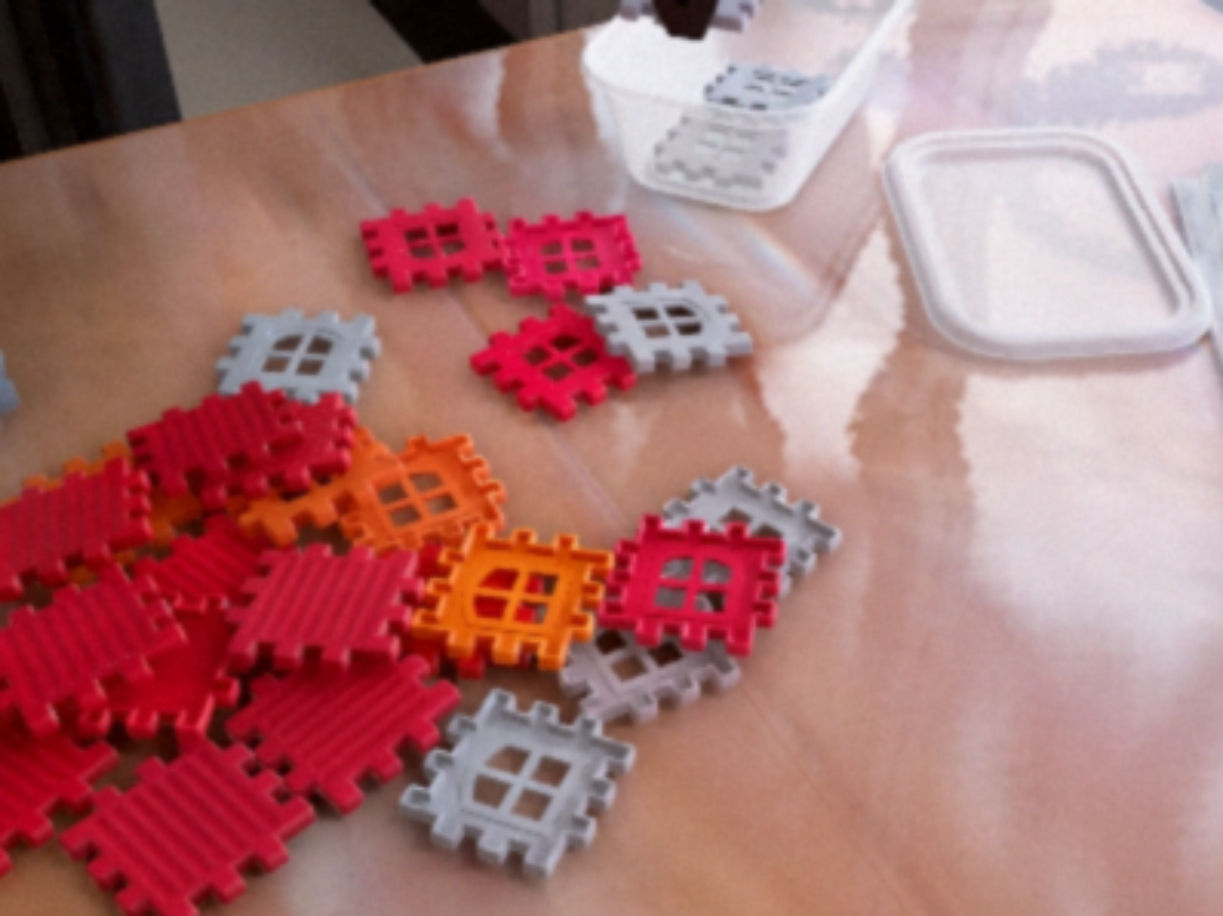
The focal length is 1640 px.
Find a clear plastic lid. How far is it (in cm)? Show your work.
Position in the image: (1061, 216)
Endpoints: (906, 249), (1176, 234)
Apparent size = √((1176 − 906)² + (249 − 234)²) = 270 px
Actual size ≈ 11.2 cm
Depth = focal length × actual size / apparent size = 1640 × 11.2 / 270 = 68.0 cm
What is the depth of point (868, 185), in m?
0.71
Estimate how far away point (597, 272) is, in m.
0.66
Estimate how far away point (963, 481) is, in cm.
57.4
